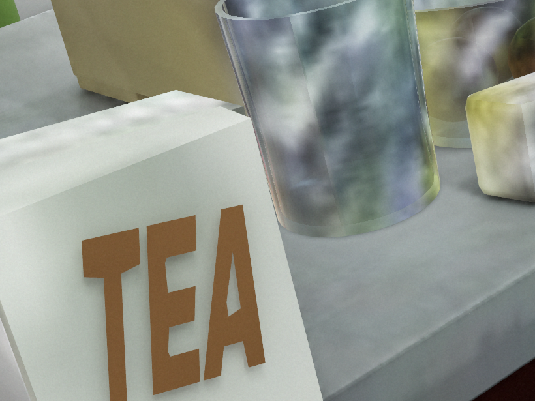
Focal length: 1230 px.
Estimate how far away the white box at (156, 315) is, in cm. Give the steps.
Actual size ≈ 8.3 cm
Edges: (15, 357), (290, 276)
Size in pixels = √((290 − 15)² + (357 − 276)²) = 287 px
Distance from the camera = focal length × actual size / size in pixels = 1230 × 8.3 / 287 = 35.6 cm
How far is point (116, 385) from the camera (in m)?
0.345
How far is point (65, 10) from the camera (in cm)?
74.4
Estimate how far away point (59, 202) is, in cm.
32.5
